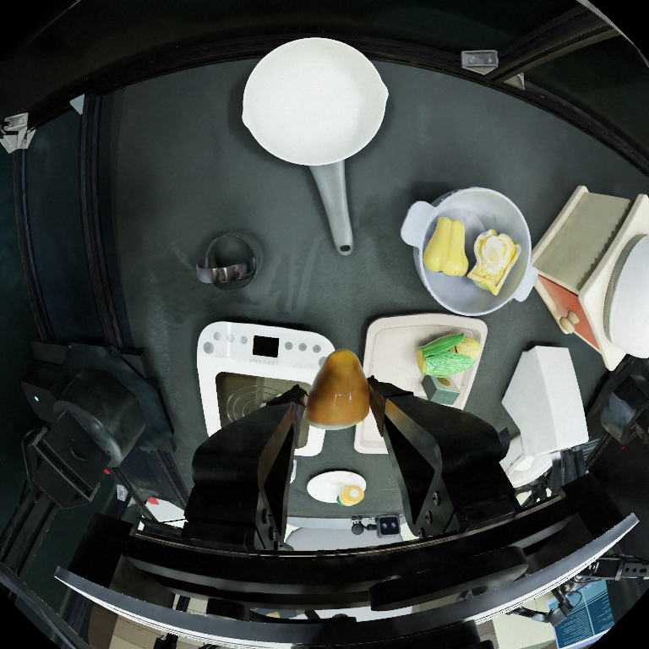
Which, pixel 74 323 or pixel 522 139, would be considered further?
pixel 74 323

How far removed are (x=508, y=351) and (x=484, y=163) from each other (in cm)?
24.1

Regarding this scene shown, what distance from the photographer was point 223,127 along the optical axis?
22.2cm

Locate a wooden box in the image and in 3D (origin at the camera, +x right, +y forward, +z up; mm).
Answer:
[597, 238], at (279, 190, 87)

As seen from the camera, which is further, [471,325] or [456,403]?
[456,403]

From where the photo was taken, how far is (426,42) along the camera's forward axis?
173 mm

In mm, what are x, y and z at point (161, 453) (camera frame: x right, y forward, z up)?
(-284, 413, -225)

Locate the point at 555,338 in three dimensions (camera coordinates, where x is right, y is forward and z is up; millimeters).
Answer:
(337, 325, -20)

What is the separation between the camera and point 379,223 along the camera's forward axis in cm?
26.7

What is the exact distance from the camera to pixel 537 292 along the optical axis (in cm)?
29.6

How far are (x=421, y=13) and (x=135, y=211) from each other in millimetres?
338

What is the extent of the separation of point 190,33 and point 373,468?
2.013 feet

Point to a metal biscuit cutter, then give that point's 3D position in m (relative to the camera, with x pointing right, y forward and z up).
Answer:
(223, 280), at (-0.080, 0.218, 0.035)

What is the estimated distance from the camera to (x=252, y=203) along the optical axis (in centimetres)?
25.7

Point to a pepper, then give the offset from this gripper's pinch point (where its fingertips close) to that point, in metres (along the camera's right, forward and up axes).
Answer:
(452, 241), offset (0.115, 0.101, 0.113)

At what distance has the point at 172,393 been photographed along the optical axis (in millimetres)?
358

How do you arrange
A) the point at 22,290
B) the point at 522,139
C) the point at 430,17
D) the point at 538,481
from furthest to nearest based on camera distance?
1. the point at 538,481
2. the point at 22,290
3. the point at 522,139
4. the point at 430,17

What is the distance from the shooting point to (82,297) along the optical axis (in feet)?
0.970

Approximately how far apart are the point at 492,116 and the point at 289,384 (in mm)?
368

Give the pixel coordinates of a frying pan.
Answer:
(285, 91)

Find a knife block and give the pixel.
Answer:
(536, 395)

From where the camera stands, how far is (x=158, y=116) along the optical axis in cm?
20.9
